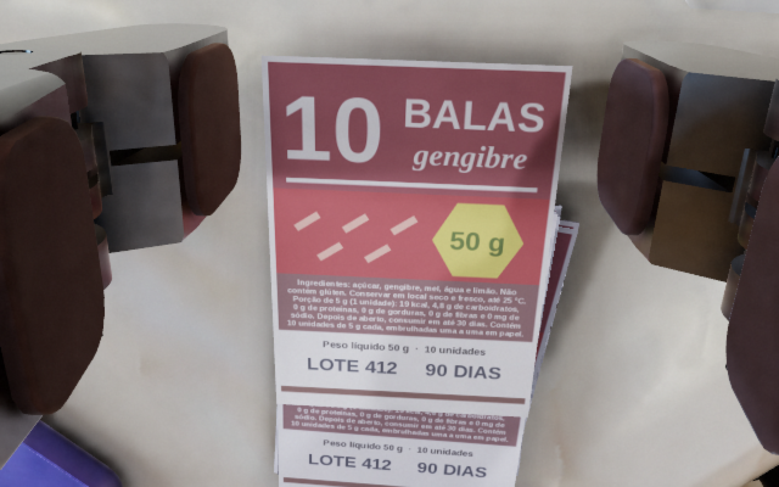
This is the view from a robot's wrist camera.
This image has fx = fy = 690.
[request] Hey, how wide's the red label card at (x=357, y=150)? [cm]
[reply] 6.7 cm
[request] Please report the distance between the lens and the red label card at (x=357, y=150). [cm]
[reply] 15.7 cm
